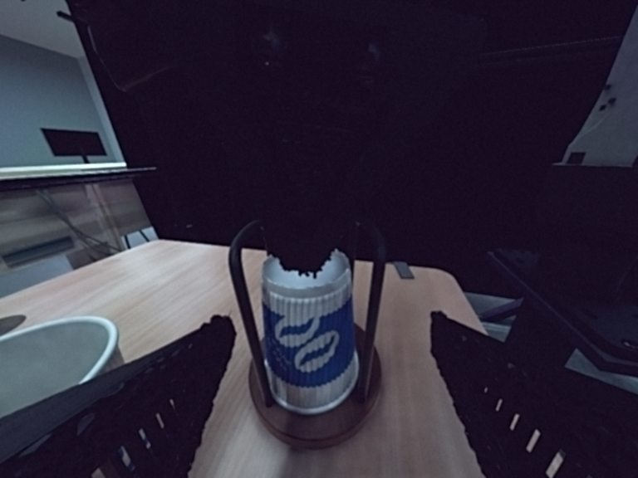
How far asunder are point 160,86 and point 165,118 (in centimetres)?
149.9

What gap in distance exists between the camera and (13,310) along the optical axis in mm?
251

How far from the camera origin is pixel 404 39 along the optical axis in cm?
3.9

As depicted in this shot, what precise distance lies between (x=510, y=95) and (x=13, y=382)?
1350 mm

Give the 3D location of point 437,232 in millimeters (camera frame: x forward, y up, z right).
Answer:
(1099, 34, 649)

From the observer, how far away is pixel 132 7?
72mm

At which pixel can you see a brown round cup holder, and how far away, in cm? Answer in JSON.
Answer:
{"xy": [343, 429], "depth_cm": 12.3}

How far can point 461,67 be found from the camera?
42 mm

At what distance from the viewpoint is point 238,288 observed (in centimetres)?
9.7

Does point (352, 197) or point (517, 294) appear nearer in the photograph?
point (352, 197)

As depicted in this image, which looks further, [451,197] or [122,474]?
[451,197]

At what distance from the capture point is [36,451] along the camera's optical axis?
0.032 meters

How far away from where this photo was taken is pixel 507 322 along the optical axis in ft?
3.060

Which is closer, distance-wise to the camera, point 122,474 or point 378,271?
point 122,474

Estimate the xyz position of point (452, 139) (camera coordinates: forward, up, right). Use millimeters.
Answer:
(927, 463, 617)

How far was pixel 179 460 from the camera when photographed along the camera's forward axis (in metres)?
0.061

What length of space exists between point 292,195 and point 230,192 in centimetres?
156.5

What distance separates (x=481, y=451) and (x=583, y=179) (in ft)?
0.864
